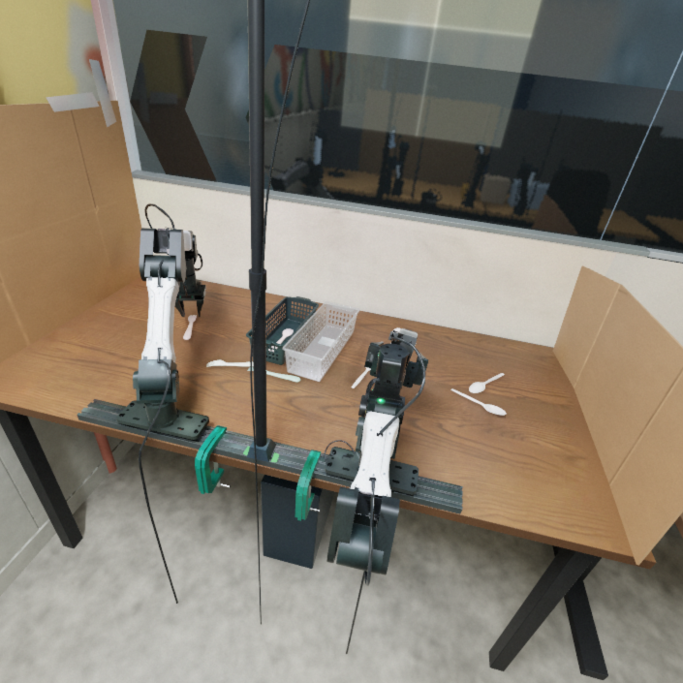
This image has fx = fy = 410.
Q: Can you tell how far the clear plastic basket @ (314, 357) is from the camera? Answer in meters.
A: 1.13 metres
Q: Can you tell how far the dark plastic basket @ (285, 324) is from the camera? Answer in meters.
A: 1.43 metres
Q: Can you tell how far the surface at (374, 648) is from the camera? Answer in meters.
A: 1.27 metres
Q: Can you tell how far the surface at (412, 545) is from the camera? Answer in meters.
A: 1.57 metres
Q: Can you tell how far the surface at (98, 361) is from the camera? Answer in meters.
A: 1.18 metres
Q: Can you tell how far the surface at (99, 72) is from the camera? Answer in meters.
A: 1.28 metres
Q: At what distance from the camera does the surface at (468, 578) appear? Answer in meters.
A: 1.48 metres
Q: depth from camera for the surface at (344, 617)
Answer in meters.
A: 1.34 metres
